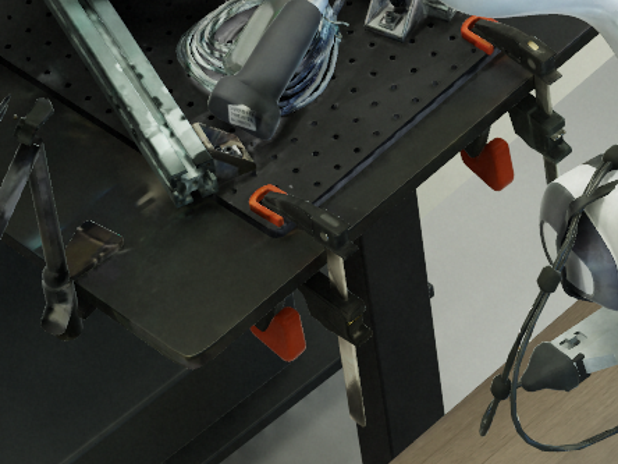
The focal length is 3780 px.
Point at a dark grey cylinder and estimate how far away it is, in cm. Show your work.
Pixel: (258, 98)
Opposite edges: (238, 35), (300, 61)
Apparent size = √((300 − 238)² + (61 − 35)²) = 67 px
Actual size ≈ 5.7 cm
Depth = focal length × actual size ÷ apparent size = 3780 × 5.7 ÷ 67 = 321.6 cm
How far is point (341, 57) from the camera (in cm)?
330.5
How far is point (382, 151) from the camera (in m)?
3.252
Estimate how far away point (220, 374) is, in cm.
382.1
